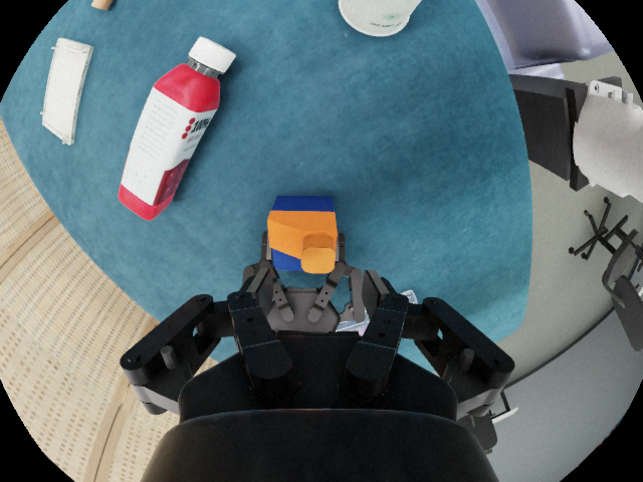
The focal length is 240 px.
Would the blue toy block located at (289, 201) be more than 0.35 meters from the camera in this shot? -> No
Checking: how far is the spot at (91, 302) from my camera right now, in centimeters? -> 46.0 centimeters
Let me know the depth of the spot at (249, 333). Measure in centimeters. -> 7.4 centimeters
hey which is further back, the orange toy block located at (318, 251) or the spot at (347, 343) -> The orange toy block located at (318, 251)
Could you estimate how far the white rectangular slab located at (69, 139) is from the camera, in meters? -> 0.186 meters
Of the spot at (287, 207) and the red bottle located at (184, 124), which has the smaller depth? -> The red bottle located at (184, 124)
